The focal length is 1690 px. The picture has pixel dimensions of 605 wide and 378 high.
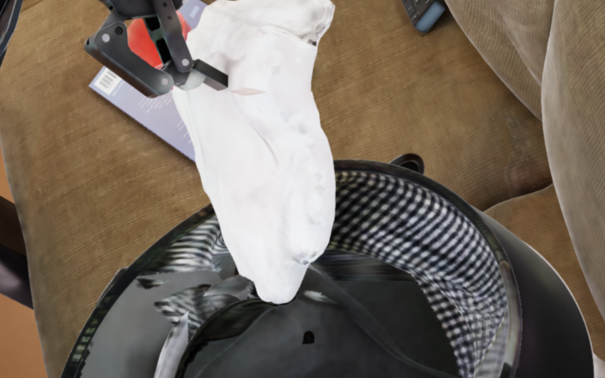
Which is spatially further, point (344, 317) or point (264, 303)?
point (344, 317)

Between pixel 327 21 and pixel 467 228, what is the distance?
17.4cm

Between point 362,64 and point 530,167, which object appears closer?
point 530,167

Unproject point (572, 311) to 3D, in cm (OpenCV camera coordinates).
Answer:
(18.6, 8.5, 116.5)

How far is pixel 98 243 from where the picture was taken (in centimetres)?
184.4

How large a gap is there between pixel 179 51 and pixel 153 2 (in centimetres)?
3.5

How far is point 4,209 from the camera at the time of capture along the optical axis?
1.978m

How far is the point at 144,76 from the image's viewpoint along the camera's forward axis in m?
1.083

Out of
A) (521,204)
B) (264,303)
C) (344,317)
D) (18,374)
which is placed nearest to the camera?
(264,303)

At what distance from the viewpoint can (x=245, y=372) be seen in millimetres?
1308

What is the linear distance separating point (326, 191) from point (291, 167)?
0.028 m

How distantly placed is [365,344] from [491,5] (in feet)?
1.165

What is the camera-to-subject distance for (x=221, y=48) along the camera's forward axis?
112.9 centimetres

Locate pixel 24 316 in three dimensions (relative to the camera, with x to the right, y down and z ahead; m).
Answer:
(-0.415, 0.190, 2.528)

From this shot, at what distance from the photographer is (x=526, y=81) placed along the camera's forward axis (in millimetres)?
1602

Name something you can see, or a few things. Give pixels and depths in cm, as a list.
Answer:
- white cloth [263, 167]: 111.0 cm

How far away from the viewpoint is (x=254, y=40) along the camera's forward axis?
1075mm

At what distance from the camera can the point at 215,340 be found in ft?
4.135
